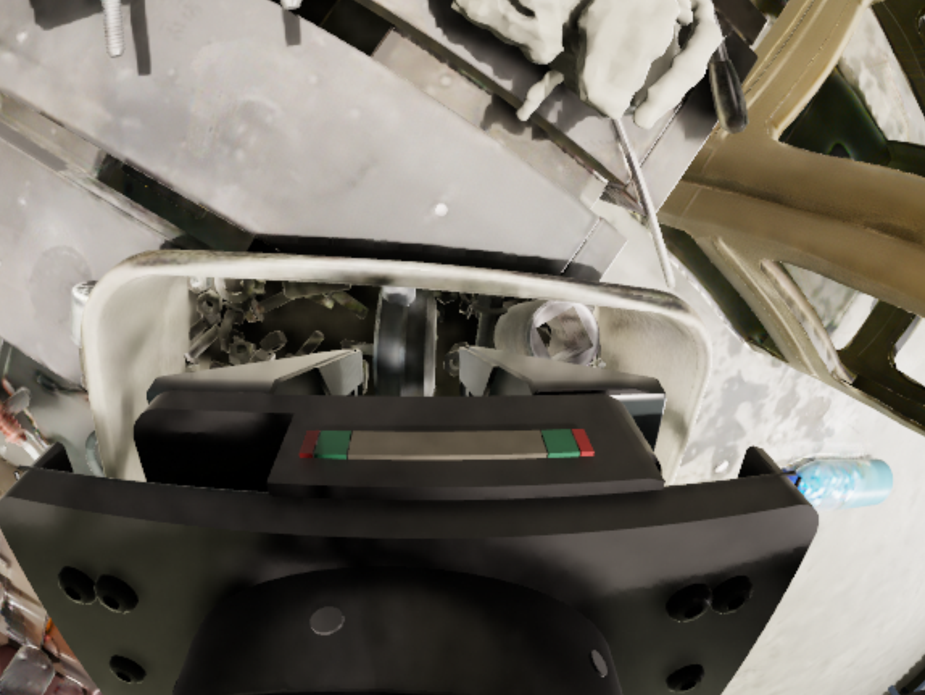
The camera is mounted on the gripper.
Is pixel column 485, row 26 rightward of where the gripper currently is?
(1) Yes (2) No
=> 1
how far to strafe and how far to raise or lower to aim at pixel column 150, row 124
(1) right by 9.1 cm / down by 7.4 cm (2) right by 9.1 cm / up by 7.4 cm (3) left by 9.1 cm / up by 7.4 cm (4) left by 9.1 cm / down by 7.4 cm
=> 3
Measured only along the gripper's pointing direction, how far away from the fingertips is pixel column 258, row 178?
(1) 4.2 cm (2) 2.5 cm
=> 1
